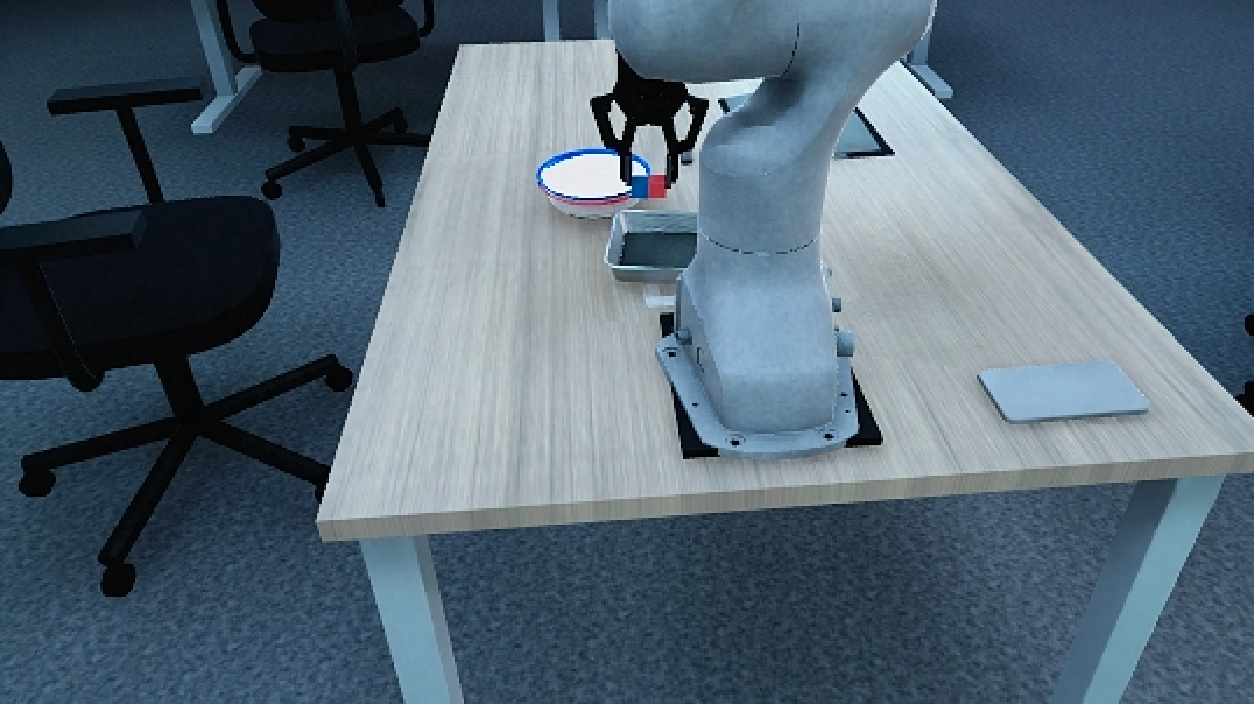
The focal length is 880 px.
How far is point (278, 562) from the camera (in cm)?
157.8
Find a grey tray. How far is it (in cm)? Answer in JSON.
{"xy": [681, 217], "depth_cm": 104.9}
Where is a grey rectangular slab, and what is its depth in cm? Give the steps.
Pixel: (1061, 399)
Edges: (988, 398), (1135, 386)
Apparent span = √((1135 − 988)² + (398 − 386)²) = 147 px
Physical span ≈ 13.6 cm
Depth = focal length × physical span ÷ apparent span = 880 × 13.6 ÷ 147 = 81.4 cm
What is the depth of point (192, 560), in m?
1.585
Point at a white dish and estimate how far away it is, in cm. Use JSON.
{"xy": [621, 206], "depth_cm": 107.9}
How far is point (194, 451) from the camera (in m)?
1.825
